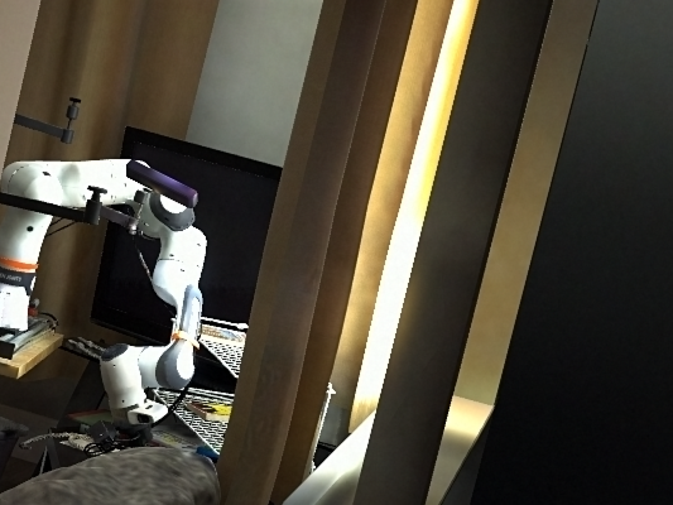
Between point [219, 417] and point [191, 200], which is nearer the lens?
Point [191, 200]
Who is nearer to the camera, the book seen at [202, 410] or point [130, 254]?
The book seen at [202, 410]
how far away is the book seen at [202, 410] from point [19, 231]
2.1 feet
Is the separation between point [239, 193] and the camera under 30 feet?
Yep
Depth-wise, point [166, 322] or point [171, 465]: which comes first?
Point [171, 465]
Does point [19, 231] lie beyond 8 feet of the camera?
Yep
